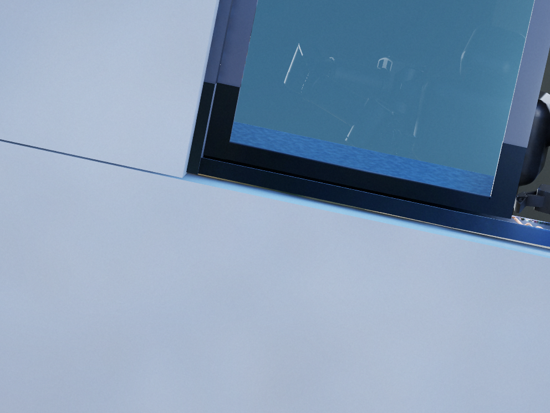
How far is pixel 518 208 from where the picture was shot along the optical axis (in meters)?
4.334

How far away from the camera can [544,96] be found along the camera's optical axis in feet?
15.566

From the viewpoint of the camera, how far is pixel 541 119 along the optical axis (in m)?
4.662

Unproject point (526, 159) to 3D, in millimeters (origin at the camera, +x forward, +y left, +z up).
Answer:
(4685, -636, 120)

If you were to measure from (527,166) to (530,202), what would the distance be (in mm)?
317

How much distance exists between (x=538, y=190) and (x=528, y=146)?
313 mm

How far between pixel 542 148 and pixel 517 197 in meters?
0.373

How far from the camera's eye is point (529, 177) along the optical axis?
470.3 centimetres

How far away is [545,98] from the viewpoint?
15.496 ft

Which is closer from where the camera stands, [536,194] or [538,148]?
[536,194]

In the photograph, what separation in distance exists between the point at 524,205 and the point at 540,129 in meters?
0.363

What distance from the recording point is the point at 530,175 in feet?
15.423

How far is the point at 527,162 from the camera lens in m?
4.688

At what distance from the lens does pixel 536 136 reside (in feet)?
15.329

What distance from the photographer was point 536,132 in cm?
466.9

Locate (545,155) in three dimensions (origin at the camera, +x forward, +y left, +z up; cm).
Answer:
(479.0, -69.8, 13.1)

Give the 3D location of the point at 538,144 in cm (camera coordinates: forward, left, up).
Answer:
(468.0, -66.3, 15.7)

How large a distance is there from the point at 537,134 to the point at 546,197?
1.086ft

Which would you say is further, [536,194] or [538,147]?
[538,147]

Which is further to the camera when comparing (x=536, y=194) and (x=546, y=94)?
(x=546, y=94)
